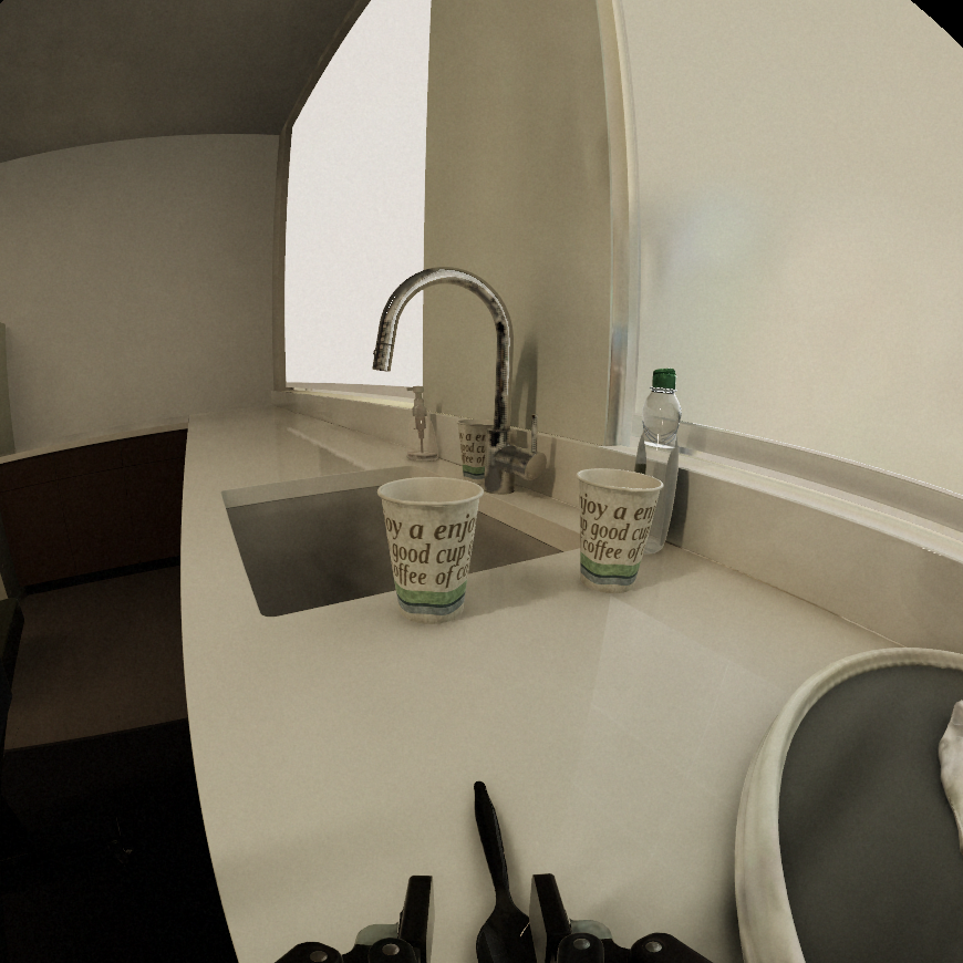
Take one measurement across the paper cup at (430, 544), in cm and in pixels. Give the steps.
Actual size ~ 13.4 cm
Opposite edges: (430, 477), (430, 624)
Apparent size = 624 - 477 = 147 px
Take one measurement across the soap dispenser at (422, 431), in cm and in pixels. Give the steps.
Actual size ~ 17.1 cm
Opposite edges: (422, 386), (422, 460)
Apparent size = 460 - 386 = 74 px
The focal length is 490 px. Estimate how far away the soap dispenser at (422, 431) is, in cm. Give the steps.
Distance from the camera = focal length * actual size / apparent size = 490 * 17.1 / 74 = 113.2 cm
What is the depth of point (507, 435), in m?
0.808
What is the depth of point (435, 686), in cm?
34.0
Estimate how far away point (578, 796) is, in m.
0.243
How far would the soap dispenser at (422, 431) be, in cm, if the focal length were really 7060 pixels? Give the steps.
Distance from the camera = focal length * actual size / apparent size = 7060 * 17.1 / 74 = 1631.4 cm
